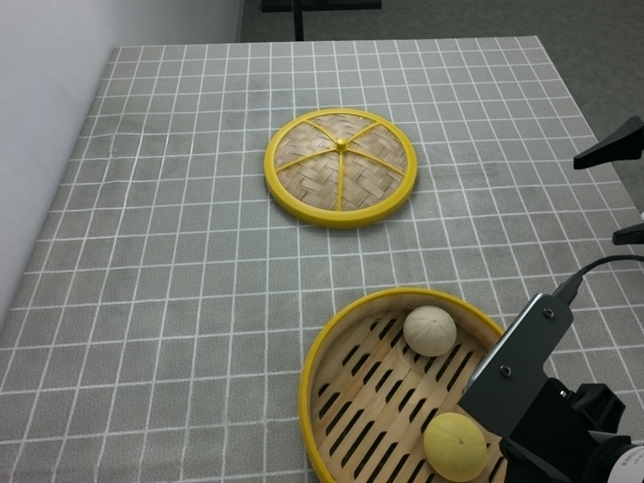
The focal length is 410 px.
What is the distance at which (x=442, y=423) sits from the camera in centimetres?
36.1

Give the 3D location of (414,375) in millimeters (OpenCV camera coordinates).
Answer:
(95, 136, 415)

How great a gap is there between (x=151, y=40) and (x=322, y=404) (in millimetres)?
929

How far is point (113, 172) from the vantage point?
607mm

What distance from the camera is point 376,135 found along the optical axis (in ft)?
1.97

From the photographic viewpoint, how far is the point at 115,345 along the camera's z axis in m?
0.47

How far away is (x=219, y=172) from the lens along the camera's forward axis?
23.76 inches

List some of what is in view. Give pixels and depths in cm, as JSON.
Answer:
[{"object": "yellow steamed bun", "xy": [455, 454], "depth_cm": 34.2}, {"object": "bamboo steamer basket", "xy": [398, 425], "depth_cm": 39.0}, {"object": "bamboo steamer lid", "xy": [338, 171], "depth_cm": 55.4}, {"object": "white steamed bun", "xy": [430, 337], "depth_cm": 40.0}]

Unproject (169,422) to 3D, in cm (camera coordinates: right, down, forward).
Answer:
(-15.2, 18.2, 42.2)

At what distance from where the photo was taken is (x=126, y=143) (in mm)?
637

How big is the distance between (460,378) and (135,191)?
1.587 feet

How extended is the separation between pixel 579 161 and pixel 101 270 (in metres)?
0.58

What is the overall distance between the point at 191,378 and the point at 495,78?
2.215 feet

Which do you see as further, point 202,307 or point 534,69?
point 534,69

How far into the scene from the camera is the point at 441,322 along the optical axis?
0.41m

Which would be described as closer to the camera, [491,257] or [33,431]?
[33,431]

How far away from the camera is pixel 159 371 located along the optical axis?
17.71 inches

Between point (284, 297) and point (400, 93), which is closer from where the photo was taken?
point (284, 297)
